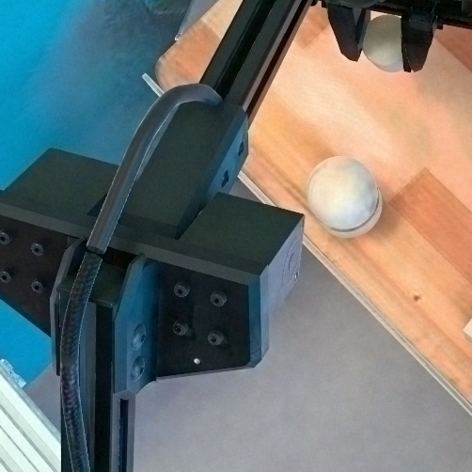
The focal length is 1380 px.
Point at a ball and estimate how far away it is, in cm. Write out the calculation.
Pixel: (353, 194)
Endpoints: (342, 156), (342, 229)
Size in pixels = 229 − 156 = 73 px
Actual size ≈ 4.2 cm
Distance from the camera = focal length × actual size / size in pixels = 1380 × 4.2 / 73 = 79.4 cm
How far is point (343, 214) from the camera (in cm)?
78.4
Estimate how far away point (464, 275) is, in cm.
80.4
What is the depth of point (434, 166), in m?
0.82
